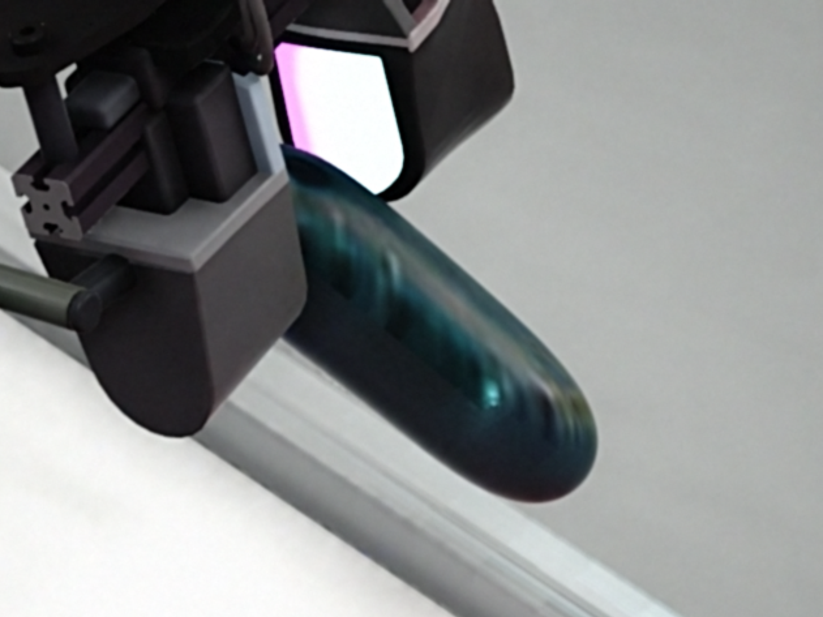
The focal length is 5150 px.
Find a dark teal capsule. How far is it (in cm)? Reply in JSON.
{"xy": [399, 301], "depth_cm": 75.4}
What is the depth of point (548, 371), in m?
0.763
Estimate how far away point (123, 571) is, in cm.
83.7
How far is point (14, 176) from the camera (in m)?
0.709
